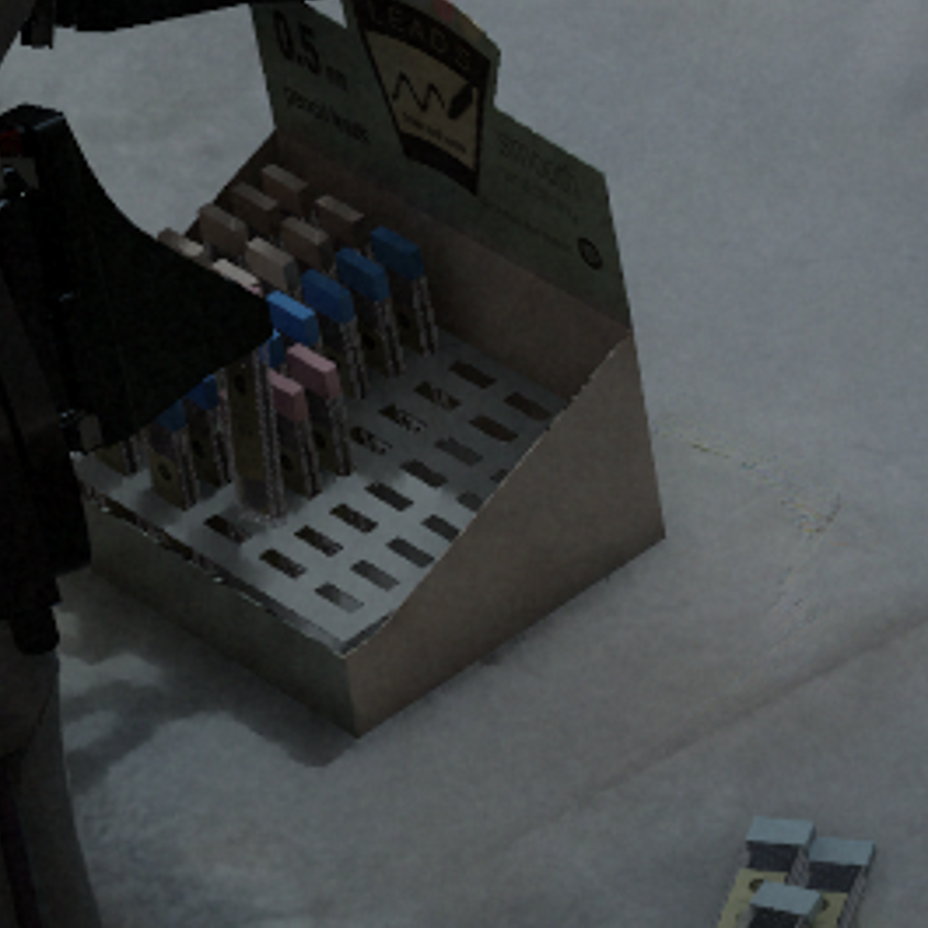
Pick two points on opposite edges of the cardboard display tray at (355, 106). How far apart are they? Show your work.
Physical size ~ 18.5 cm
Opposite edges: (287, 696), (517, 119)
Size in pixels = sqrt((517 - 287)**2 + (696 - 119)**2) = 621 px
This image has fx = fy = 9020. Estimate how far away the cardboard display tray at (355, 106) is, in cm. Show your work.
Depth = focal length * physical size / size in pixels = 9020 * 18.5 / 621 = 268.7 cm
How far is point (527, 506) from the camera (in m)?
2.68
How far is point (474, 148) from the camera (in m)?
2.71
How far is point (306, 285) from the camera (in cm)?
274.0
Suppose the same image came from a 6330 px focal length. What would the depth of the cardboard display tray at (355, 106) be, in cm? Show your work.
Depth = focal length * physical size / size in pixels = 6330 * 18.5 / 621 = 188.6 cm
